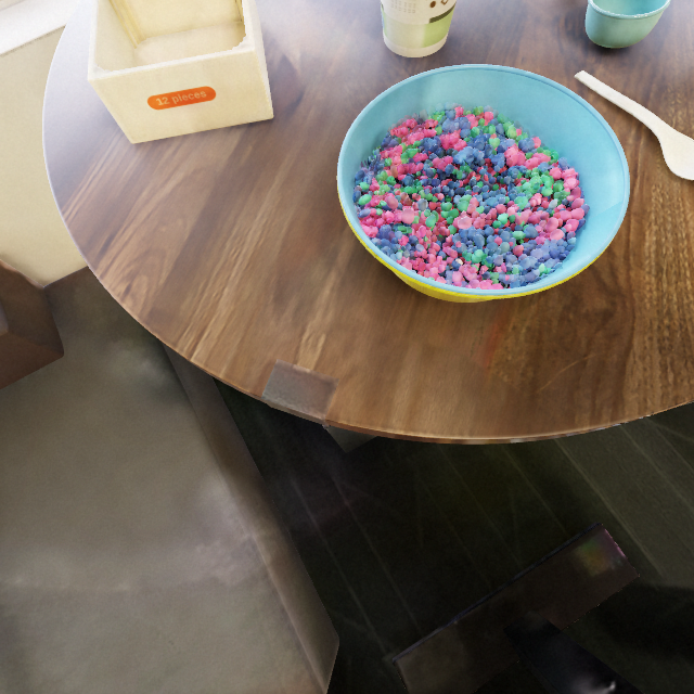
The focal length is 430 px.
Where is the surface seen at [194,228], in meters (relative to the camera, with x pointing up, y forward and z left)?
(0.096, 0.342, 0.123)

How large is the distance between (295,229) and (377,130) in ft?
0.31

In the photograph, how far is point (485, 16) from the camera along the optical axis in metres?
0.40

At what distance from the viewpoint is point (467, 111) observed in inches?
12.10

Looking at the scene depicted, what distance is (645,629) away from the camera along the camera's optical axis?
1099 mm

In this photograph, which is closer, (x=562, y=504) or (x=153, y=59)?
(x=153, y=59)

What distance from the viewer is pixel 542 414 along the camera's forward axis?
0.28 meters

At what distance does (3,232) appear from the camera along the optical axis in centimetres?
103.3

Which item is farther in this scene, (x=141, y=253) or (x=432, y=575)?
(x=432, y=575)

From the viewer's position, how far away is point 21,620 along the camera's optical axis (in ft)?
2.69

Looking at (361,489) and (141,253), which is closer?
(141,253)

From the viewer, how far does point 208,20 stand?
1.339 ft

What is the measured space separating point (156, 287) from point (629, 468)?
1.38 metres

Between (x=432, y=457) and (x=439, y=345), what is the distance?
41.44 inches

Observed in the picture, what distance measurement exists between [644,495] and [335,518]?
0.88 meters

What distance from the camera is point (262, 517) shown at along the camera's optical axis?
1016 millimetres

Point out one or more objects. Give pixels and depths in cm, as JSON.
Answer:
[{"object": "colorful lumps", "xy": [402, 140], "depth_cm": 30.3}, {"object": "bowl", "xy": [570, 138], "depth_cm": 28.5}, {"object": "off-white spoon", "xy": [677, 148], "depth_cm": 33.3}]

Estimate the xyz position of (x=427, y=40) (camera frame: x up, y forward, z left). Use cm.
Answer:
(27.1, 37.6, -7.1)
